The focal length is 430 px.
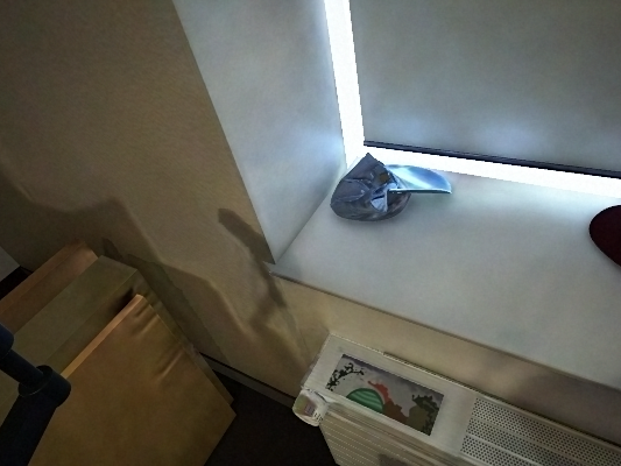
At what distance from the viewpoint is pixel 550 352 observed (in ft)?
1.882

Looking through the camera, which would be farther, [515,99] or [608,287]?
[515,99]

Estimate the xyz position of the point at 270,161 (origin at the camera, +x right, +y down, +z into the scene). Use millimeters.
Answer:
(-65, -119, 711)

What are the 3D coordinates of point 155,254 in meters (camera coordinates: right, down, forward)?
(-0.381, 0.053, 1.070)

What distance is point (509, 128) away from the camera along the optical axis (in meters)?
0.773

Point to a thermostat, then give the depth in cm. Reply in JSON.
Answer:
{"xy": [312, 408], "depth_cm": 76.5}

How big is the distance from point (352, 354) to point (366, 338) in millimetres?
44

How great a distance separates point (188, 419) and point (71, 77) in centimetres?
93.3

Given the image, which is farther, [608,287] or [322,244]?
[322,244]

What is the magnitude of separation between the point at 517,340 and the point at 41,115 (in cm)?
93.9

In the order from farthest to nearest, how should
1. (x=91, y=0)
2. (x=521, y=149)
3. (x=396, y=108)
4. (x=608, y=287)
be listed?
(x=396, y=108), (x=521, y=149), (x=608, y=287), (x=91, y=0)

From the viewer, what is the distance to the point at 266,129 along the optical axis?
0.682 m

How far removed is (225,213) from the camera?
29.89 inches

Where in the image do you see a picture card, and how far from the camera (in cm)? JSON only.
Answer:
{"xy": [375, 393], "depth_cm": 75.7}

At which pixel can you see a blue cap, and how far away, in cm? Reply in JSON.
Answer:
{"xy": [393, 192], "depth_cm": 78.1}

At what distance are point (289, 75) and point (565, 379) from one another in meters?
0.624

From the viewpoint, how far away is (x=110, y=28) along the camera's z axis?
57.3 cm

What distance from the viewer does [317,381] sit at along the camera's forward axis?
796 mm

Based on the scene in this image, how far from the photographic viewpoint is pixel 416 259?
73.8 centimetres

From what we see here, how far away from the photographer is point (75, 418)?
90.2 cm
